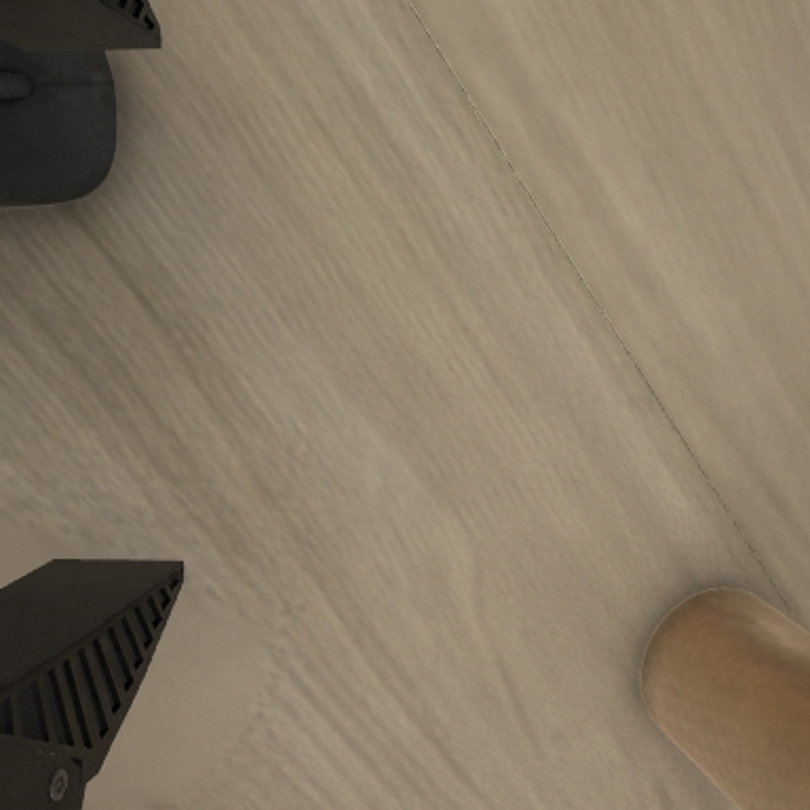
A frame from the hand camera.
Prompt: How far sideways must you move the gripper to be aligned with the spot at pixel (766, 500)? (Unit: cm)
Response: right 17

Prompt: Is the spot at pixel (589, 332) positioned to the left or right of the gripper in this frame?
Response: right

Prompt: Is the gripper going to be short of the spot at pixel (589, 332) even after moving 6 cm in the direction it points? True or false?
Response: True

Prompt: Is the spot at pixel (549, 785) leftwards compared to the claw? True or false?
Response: False

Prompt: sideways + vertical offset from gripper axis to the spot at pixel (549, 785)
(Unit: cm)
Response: right 9 / down 18

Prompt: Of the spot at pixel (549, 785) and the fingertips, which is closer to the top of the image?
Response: The fingertips

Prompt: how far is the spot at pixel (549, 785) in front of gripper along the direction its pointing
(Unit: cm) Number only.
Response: 13

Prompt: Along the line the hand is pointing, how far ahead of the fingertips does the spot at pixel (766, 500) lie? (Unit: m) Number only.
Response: 0.16

